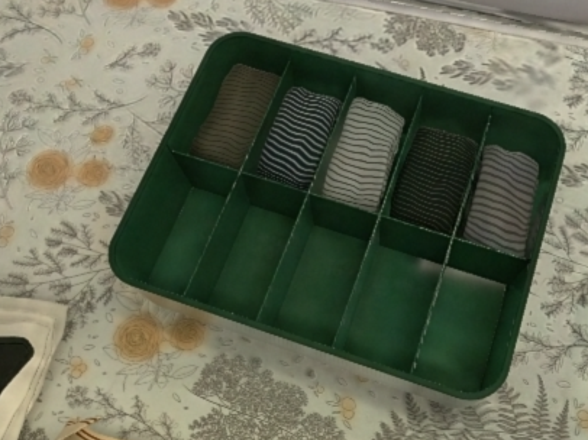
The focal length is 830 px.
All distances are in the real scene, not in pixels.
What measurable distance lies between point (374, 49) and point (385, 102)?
0.10 m

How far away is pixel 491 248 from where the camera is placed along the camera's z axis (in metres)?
0.64

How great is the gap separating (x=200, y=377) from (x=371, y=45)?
0.35 metres

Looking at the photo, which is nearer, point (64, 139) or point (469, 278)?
point (469, 278)

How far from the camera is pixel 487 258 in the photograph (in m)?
0.65

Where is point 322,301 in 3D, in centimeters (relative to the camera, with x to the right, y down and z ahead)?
(2.4, 6.7, 69.2)

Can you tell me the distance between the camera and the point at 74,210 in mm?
747

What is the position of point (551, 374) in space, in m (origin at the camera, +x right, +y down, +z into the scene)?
(0.205, 0.122, 0.656)

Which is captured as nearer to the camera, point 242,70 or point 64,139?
point 242,70

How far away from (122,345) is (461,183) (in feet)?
1.00

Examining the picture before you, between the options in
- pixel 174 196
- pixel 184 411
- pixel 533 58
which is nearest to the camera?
pixel 184 411

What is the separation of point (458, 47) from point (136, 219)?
34.8 cm

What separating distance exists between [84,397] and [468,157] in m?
0.36

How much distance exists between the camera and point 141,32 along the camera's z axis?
817 millimetres

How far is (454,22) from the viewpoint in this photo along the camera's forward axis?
31.84 inches

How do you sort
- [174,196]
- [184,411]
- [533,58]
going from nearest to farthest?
1. [184,411]
2. [174,196]
3. [533,58]

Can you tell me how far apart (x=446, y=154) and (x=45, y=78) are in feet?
1.30

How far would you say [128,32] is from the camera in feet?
2.68

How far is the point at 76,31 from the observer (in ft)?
2.70

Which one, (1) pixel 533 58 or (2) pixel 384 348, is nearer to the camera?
(2) pixel 384 348

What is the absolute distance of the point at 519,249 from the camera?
2.077 ft

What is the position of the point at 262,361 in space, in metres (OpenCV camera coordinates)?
(-0.024, 0.113, 0.681)

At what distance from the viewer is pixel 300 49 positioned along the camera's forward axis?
692 mm
